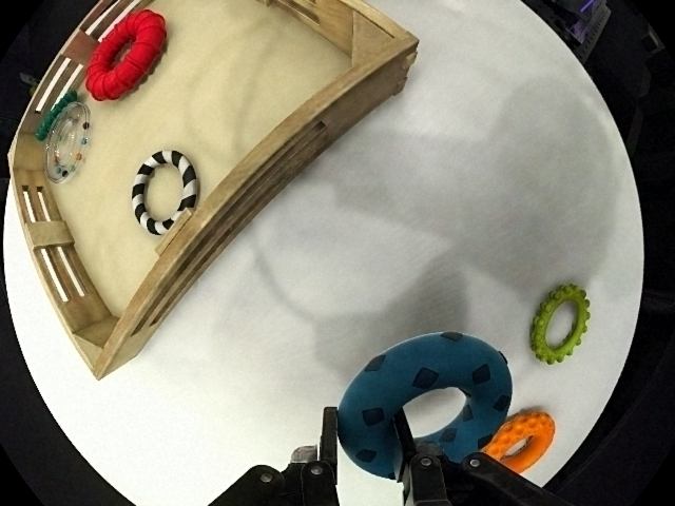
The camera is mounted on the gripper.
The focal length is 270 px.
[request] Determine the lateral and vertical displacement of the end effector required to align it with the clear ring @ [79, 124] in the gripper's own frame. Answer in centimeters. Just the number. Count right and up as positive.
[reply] (-24.4, 19.4)
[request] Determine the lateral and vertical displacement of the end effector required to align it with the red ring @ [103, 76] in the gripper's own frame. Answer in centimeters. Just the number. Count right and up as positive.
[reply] (-20.7, 22.8)
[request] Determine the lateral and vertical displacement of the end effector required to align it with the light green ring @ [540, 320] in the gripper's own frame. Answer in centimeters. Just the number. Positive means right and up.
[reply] (13.6, 3.0)
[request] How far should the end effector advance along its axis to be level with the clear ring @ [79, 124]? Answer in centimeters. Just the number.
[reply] 4.7
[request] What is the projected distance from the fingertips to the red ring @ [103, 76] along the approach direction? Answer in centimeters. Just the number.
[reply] 3.8
